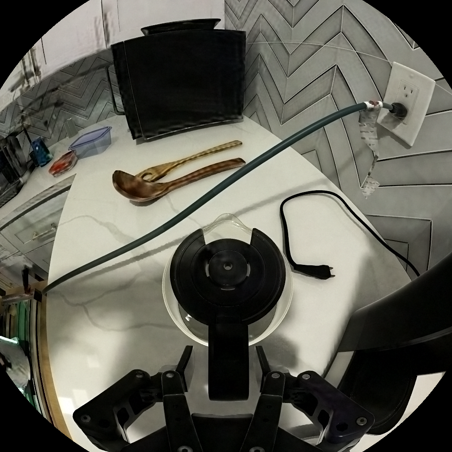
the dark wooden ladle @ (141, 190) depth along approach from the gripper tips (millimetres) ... 187
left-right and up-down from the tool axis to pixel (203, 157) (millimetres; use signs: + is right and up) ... -53, 293
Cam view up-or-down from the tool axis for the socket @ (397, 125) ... up
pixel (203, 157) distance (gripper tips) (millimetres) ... 400
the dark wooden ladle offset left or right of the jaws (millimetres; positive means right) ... -164
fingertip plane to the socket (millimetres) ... 17
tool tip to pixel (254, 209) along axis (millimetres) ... 173
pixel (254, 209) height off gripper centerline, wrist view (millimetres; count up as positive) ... 150
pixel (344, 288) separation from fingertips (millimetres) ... 196
